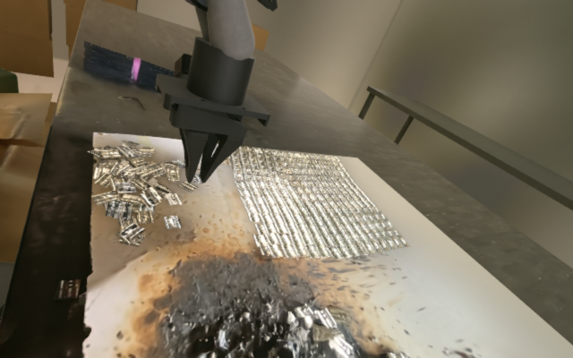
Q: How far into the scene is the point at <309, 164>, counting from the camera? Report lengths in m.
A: 0.526
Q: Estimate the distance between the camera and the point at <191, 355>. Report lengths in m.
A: 0.195
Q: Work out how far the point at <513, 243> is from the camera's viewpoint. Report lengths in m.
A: 0.624
